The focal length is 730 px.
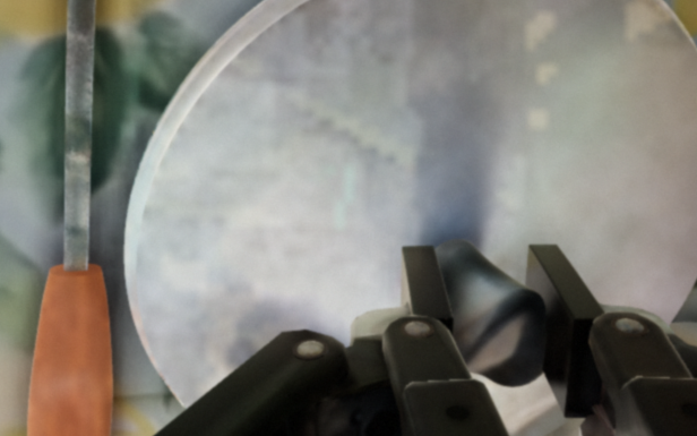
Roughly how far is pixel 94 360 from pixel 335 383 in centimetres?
9.2

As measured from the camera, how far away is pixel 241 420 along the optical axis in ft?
0.336

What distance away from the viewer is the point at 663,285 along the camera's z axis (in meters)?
0.200

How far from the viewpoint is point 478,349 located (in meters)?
0.148

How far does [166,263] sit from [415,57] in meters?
0.070

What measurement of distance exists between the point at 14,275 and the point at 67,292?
17mm

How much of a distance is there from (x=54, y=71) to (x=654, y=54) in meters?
0.133

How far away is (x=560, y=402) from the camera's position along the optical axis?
0.469ft

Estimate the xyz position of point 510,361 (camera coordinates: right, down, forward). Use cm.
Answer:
(3.4, 3.0, 15.2)

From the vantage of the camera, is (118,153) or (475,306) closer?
(475,306)

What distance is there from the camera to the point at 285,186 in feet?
0.516

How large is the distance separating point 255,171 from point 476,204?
0.173 feet

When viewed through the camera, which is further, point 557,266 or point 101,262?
point 101,262

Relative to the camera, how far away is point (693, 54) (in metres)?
0.167

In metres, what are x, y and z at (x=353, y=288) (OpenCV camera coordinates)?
(0.001, 0.017, 0.174)

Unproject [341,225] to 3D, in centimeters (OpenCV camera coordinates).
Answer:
(-0.2, 0.2, 16.5)

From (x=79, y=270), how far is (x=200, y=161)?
4.7 cm

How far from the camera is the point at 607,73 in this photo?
163 millimetres

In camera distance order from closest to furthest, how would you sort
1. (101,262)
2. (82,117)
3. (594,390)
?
1. (594,390)
2. (82,117)
3. (101,262)

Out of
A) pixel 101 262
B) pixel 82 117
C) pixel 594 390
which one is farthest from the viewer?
pixel 101 262

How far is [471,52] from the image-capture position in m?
0.152

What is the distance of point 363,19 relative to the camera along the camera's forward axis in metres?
0.144

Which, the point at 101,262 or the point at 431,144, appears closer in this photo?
the point at 431,144
